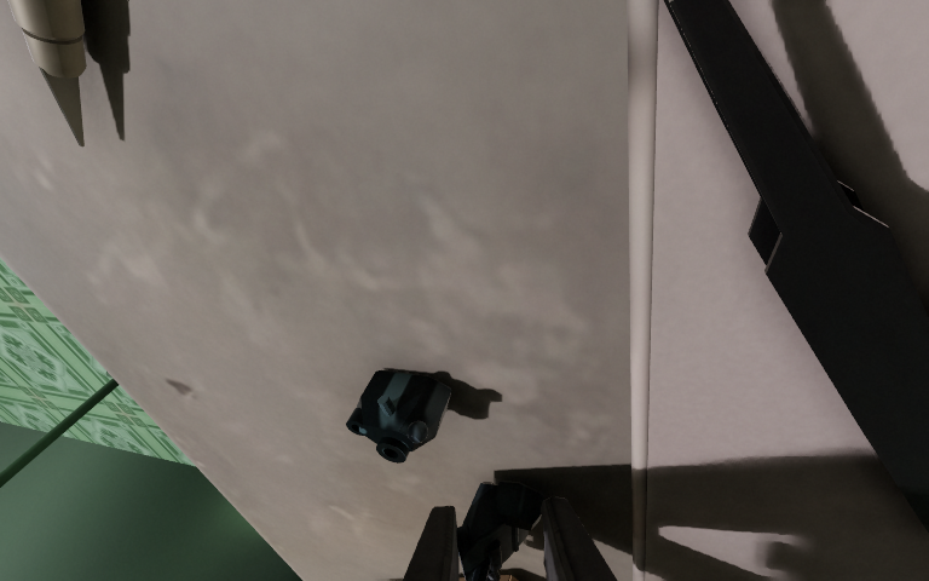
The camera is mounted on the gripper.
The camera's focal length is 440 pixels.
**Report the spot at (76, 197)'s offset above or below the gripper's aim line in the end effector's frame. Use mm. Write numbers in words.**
Sixty-five millimetres up.

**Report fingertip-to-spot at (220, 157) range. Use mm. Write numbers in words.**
Eighty-eight millimetres.

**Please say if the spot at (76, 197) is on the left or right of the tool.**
Left.

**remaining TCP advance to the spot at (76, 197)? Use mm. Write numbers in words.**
Twenty-one millimetres.

